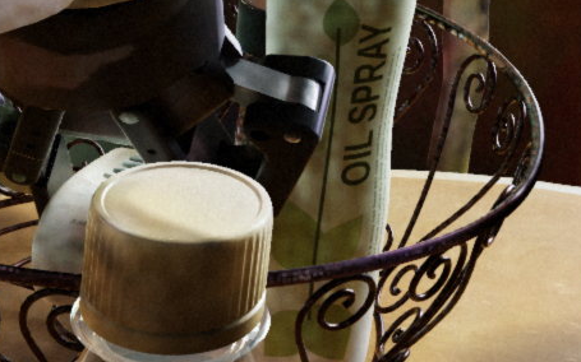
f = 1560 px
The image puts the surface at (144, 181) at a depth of 28.2 cm.
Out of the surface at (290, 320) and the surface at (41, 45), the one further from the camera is the surface at (290, 320).
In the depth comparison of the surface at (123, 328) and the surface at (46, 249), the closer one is the surface at (123, 328).
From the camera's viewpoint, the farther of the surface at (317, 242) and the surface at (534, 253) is the surface at (534, 253).
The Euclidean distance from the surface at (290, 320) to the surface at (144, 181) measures 29.6 cm.
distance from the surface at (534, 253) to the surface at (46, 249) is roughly 30.8 cm
